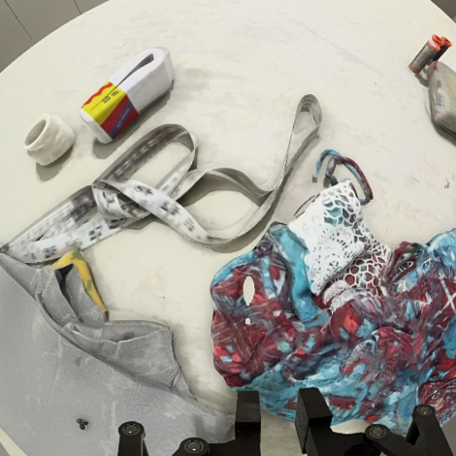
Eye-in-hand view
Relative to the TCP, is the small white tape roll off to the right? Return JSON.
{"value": false}
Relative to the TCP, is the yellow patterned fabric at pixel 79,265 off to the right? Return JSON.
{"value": false}
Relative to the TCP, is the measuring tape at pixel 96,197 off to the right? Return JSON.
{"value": false}
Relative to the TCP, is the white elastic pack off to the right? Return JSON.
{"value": false}
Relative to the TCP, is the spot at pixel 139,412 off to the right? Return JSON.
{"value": false}
